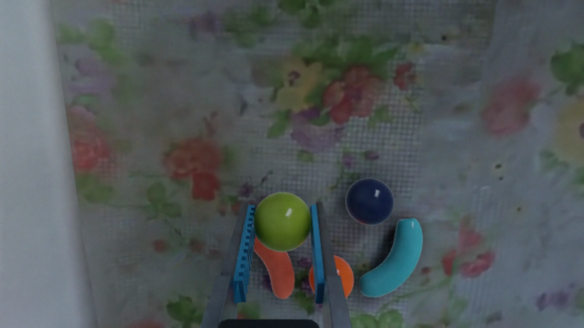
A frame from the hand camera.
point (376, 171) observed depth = 0.203 m
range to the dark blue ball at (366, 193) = 0.176 m
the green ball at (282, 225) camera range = 0.137 m
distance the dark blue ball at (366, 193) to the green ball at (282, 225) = 0.067 m
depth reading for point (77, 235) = 0.237 m
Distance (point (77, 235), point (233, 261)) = 0.201 m
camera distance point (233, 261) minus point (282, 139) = -0.086 m
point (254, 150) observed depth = 0.208 m
